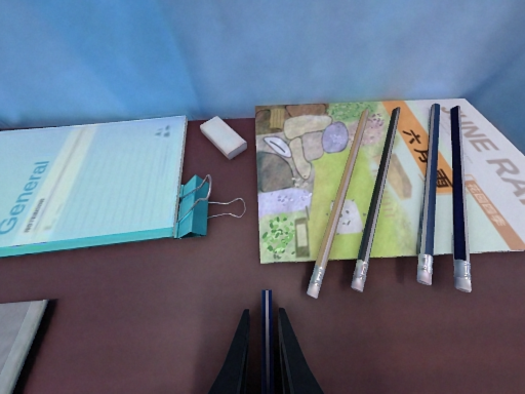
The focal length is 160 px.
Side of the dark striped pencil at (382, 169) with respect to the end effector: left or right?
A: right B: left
A
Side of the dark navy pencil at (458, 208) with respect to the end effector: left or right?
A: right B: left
A
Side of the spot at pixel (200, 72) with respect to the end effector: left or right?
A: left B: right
A
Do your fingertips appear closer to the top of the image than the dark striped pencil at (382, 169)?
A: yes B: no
B
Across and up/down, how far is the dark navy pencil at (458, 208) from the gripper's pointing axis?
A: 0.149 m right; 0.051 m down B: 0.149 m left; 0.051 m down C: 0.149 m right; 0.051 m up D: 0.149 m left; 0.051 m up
C
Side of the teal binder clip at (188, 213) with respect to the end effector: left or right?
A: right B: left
B
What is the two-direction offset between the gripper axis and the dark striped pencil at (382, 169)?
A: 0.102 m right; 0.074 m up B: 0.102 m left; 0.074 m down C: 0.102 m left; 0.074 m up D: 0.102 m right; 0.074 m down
A
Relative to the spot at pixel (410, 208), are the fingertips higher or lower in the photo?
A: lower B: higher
A
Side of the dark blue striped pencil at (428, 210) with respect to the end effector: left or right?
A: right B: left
A
